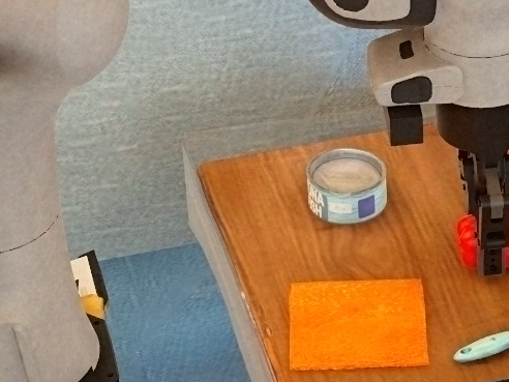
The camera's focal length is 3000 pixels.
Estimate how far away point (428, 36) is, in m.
2.255
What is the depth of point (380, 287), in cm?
237.6
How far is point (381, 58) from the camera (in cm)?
227.7
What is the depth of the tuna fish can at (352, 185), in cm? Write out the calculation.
Physical size ≈ 6.3 cm
Edges: (308, 187), (385, 184)
Apparent size = √((385 − 308)² + (187 − 184)²) = 77 px
Distance from the camera = focal length × physical size ÷ apparent size = 3000 × 6.3 ÷ 77 = 245.5 cm
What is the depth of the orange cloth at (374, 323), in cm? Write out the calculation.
Physical size ≈ 10.6 cm
Edges: (289, 327), (425, 322)
Apparent size = √((425 − 289)² + (327 − 322)²) = 136 px
Distance from the camera = focal length × physical size ÷ apparent size = 3000 × 10.6 ÷ 136 = 233.8 cm
